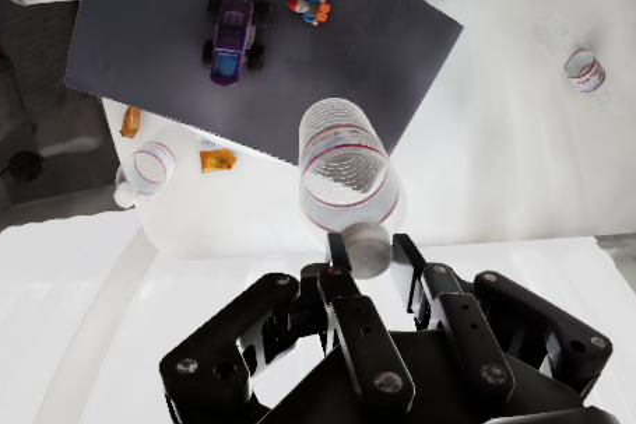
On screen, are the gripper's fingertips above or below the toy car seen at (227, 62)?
In the photo, the gripper's fingertips are below the toy car seen at (227, 62).
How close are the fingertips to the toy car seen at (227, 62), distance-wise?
18.9 cm from the fingertips.
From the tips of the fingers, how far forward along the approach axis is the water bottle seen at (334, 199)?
Something like 1.7 cm.
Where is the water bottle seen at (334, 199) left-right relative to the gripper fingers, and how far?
Should be 1.4 cm left.
